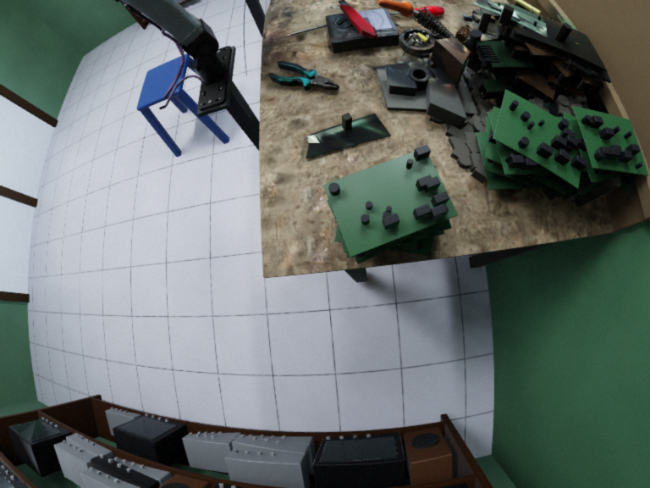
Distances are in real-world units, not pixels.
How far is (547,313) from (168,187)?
1.921m

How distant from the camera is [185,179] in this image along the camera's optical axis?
1.560 meters

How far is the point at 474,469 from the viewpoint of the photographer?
64.2cm

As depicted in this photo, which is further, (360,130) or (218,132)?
(218,132)

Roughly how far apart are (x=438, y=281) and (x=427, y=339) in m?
0.264

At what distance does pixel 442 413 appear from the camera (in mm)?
1136

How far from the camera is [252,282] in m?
1.385

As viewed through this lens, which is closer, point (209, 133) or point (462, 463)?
point (462, 463)

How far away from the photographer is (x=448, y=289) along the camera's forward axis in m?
1.239

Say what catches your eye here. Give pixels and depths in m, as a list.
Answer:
- red utility knife (349, 13): 0.518 m
- dark green board (368, 127): 0.512 m
- grey metal plate (418, 99): 0.501 m
- dark grey block (448, 106): 0.450 m

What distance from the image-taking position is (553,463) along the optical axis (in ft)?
1.784

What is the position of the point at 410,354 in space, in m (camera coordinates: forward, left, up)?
(1.215, -0.383, -0.493)

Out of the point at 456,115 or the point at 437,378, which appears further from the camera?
the point at 437,378

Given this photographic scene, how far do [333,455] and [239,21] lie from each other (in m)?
2.778

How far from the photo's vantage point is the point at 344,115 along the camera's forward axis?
1.581ft

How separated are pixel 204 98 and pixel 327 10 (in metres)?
0.392

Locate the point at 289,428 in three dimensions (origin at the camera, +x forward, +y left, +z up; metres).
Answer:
(1.230, 0.174, -0.892)

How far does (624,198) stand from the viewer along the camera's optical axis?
357 millimetres
